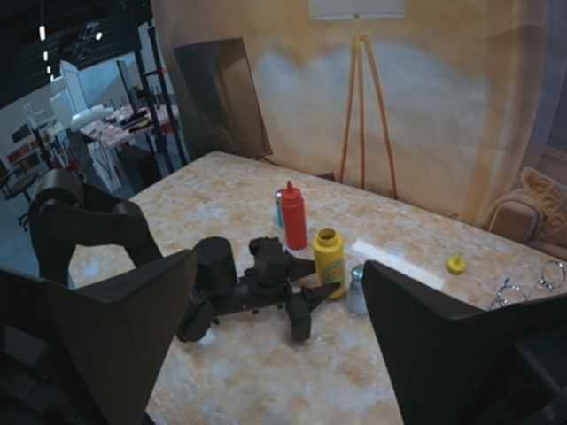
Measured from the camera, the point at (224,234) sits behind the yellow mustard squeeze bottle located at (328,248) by 262 mm.
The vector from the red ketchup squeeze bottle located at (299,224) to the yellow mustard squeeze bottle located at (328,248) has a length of 154 mm.
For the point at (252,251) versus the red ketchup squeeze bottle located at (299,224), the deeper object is the red ketchup squeeze bottle located at (299,224).
